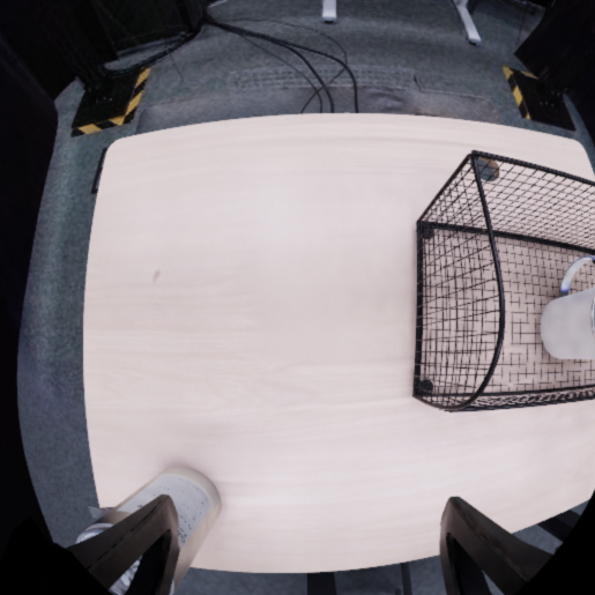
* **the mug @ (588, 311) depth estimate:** 25.6 cm
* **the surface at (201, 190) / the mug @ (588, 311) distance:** 47.2 cm
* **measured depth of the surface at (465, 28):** 114.4 cm
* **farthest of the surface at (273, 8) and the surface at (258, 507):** the surface at (273, 8)
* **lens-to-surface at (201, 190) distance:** 39.8 cm
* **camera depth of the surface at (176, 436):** 35.1 cm
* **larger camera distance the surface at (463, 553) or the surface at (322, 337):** the surface at (322, 337)
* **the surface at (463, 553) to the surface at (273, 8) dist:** 190.4 cm
